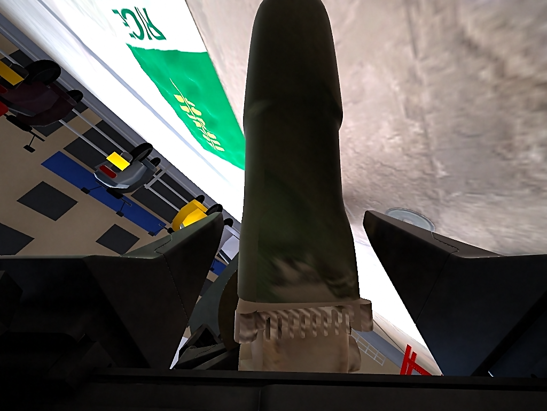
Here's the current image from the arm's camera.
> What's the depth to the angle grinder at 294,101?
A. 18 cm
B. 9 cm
B
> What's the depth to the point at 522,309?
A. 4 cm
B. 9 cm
A
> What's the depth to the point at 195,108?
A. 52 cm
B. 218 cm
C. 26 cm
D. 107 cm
A
